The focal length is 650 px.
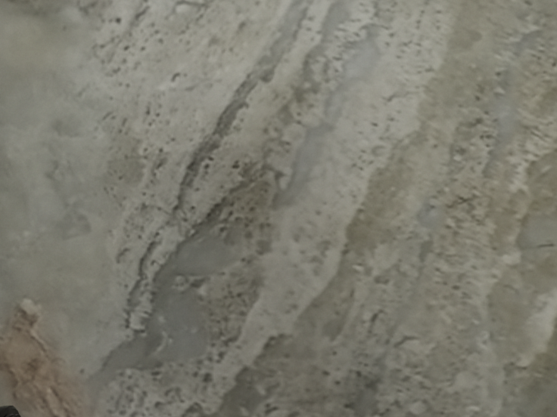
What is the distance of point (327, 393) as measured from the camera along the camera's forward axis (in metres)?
0.189

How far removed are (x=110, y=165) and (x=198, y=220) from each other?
0.035 m

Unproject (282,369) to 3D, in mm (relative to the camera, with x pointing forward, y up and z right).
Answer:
(192, -48, 1)

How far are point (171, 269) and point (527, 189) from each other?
0.364 ft

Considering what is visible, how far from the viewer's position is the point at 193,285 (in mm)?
201

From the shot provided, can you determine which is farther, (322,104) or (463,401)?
(322,104)

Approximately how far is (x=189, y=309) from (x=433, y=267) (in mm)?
75

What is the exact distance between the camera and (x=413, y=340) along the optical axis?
0.190 metres

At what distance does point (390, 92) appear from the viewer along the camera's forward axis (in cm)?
20.7

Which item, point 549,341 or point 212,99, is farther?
point 212,99

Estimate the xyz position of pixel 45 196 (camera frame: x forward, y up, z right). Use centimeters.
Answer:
(21.3, 0.4, -7.6)

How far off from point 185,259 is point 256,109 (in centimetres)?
5.3

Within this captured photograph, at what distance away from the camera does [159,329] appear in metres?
0.199

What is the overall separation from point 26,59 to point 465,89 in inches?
5.82

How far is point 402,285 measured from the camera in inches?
7.63

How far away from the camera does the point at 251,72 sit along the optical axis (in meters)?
0.214

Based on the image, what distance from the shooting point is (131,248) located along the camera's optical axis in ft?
0.676

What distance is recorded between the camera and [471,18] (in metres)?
0.209

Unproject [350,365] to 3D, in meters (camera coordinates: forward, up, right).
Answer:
(0.190, -0.046, 0.021)

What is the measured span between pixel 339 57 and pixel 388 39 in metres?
0.017

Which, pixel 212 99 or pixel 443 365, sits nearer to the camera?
pixel 443 365
